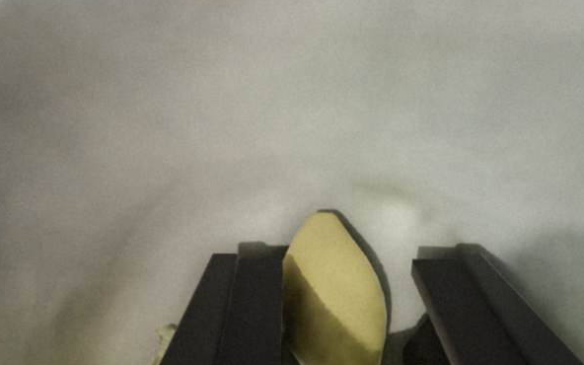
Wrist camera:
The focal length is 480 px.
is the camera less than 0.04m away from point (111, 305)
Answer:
no
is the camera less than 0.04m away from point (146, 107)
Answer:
no
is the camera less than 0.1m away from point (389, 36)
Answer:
yes
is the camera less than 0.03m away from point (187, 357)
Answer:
no
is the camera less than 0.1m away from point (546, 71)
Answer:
yes
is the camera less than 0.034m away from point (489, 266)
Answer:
no
